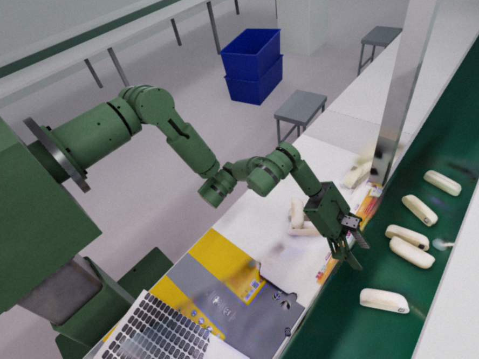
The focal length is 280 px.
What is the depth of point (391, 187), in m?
0.971
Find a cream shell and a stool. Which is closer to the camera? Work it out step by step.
Cream shell: pixel (349, 179), depth ≈ 99.5 cm
Stool: pixel (305, 101), depth ≈ 194.9 cm
Comparison: 99.5 < 194.9
Closer to the camera: cream shell
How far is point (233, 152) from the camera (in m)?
2.352
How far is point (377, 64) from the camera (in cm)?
157.3
